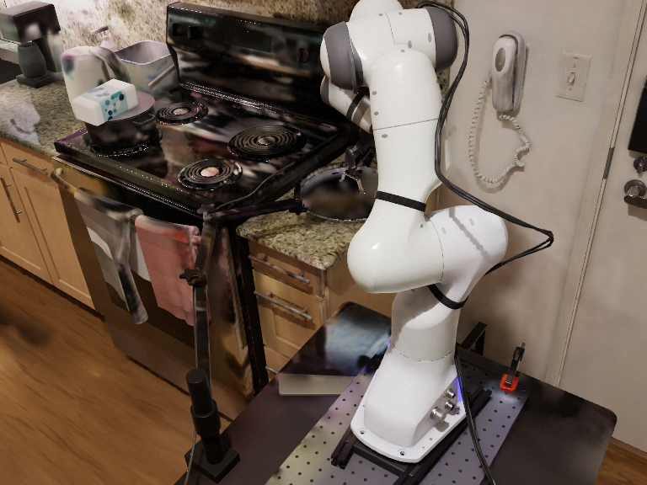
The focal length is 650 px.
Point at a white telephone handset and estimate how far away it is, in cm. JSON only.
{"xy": [499, 98], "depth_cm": 164.3}
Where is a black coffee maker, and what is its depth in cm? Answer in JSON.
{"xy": [31, 55], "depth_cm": 252.4}
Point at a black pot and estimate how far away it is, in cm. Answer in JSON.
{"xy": [130, 128], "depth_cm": 189.2}
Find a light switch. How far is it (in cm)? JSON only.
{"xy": [567, 91], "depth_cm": 160.1}
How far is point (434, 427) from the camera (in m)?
1.125
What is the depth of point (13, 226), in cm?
270.4
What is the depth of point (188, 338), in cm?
201.3
